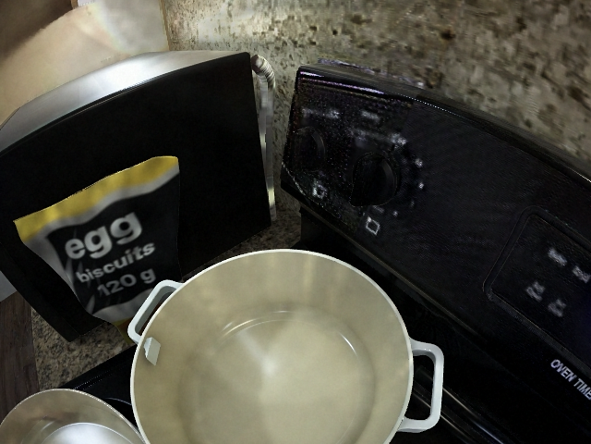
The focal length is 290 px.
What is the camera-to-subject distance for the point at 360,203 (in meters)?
0.23

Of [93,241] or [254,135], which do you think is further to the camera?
[254,135]

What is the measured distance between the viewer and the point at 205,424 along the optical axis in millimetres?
257

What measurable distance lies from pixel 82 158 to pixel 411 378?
42.6 centimetres

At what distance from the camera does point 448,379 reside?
0.28m

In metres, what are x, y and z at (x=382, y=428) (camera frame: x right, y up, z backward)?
(0.072, -0.171, -0.191)

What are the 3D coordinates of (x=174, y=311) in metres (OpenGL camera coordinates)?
(-0.127, -0.093, -0.276)

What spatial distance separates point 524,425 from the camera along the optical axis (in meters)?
0.20

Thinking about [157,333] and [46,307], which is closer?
[157,333]

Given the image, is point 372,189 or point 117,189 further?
point 117,189

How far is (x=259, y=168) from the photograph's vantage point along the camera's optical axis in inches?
19.36

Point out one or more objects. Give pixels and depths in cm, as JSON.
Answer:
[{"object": "cream pot", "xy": [345, 338], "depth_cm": 33.4}, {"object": "burner knob", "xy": [381, 173], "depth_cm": 21.4}]

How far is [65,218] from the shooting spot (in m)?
0.25

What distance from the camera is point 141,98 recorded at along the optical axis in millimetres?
309

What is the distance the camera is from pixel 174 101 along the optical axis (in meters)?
0.34

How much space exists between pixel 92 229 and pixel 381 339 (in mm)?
342

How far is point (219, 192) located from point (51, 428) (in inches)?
17.82

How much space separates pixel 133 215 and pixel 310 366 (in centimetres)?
27.9
